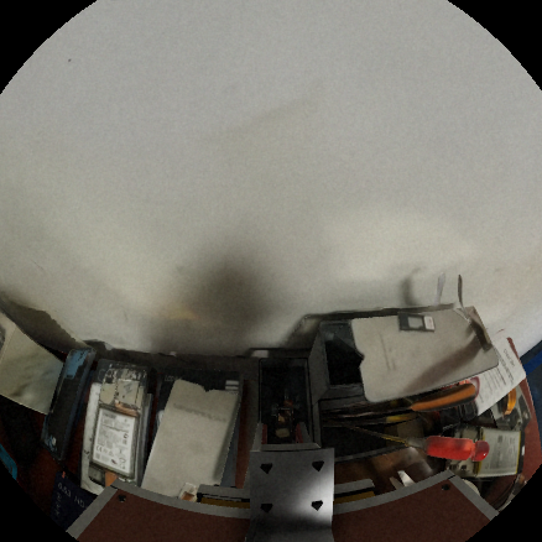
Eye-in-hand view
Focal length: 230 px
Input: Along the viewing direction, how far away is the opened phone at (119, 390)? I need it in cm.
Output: The camera is 18.2 cm from the opened phone at (119, 390).
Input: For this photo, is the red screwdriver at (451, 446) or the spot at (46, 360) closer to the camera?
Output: Should be the red screwdriver at (451, 446).
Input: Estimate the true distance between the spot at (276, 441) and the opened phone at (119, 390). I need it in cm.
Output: About 17.4 cm.
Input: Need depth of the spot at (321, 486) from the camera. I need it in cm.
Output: The spot at (321, 486) sits about 4.7 cm away.
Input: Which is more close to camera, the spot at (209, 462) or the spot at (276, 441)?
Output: The spot at (209, 462) sits closer.
